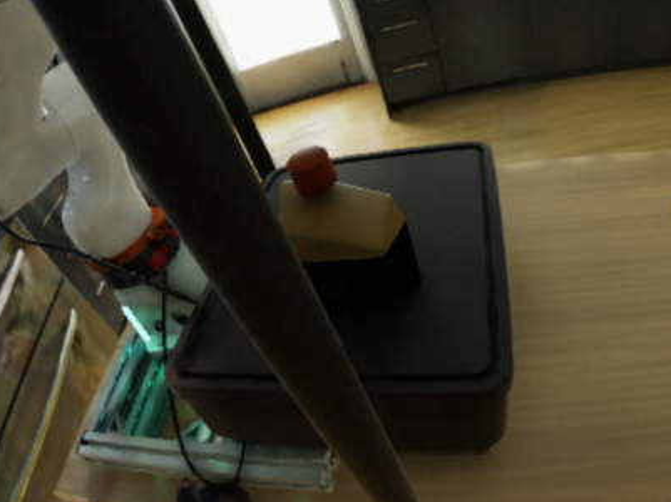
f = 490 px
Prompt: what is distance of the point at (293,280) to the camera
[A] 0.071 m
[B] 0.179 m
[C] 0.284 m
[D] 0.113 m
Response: B

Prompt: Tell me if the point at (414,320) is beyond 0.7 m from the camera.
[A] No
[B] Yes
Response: A

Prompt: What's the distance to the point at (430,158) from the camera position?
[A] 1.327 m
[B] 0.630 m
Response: B

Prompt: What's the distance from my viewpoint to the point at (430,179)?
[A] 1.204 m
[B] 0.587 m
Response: B

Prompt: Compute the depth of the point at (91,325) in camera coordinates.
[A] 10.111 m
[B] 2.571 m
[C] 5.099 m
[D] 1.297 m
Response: D

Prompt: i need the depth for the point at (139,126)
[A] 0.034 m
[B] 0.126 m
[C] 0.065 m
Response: B

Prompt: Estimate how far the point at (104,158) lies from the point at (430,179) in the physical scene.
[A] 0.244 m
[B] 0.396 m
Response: B

